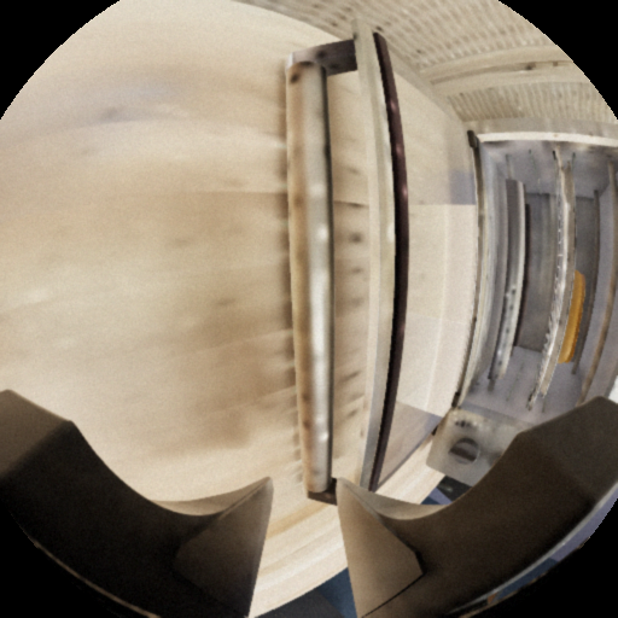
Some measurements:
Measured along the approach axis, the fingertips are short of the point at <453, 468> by 10.6 cm.
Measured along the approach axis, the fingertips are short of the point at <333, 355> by 2.8 cm.
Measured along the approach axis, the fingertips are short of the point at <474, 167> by 11.9 cm.
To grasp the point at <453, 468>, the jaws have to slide right.
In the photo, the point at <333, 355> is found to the right of the gripper.
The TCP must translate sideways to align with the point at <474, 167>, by 15.8 cm to the right.
